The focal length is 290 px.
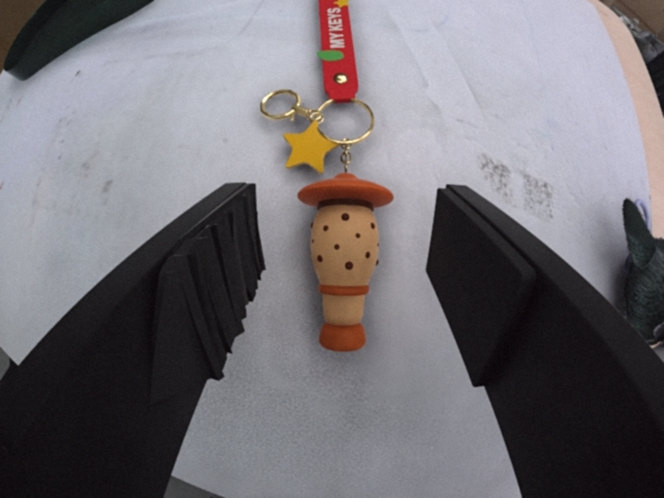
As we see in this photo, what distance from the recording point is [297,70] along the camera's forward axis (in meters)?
0.14

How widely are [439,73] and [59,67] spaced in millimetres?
343

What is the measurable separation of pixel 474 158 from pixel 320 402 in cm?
14.5

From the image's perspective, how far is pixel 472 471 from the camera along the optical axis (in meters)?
0.12

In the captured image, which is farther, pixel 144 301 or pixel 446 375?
pixel 446 375

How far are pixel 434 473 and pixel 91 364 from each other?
168 millimetres

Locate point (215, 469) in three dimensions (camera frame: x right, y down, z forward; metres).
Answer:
(-0.066, 0.125, 0.123)

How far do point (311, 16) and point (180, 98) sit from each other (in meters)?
0.10

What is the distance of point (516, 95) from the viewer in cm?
14.0

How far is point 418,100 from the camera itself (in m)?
0.14

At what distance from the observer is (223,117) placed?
0.14 m

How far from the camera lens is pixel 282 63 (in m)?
0.14

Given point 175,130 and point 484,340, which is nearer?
point 484,340

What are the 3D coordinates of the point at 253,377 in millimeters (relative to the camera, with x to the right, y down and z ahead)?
(-38, 62, 129)

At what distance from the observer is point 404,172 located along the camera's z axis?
0.14 m

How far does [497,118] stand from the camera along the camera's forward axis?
0.453 ft

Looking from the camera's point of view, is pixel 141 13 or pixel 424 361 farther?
pixel 141 13
